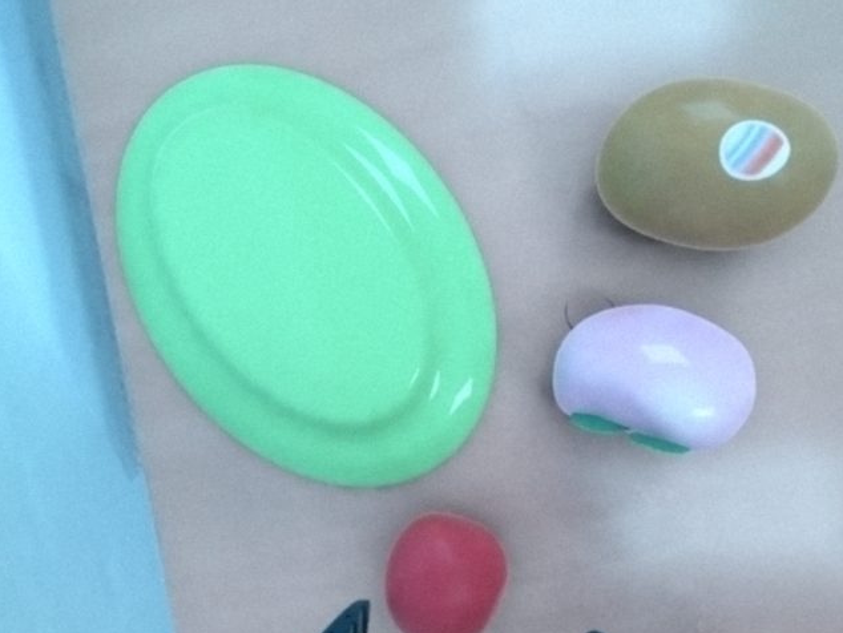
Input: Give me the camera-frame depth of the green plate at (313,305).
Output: 18.6 centimeters
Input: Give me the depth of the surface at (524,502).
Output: 19.3 centimeters
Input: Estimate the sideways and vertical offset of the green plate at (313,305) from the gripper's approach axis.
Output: left: 4.5 centimeters, up: 11.7 centimeters
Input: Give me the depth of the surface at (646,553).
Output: 18.7 centimeters
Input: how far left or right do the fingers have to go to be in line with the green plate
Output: left: 4.5 centimeters
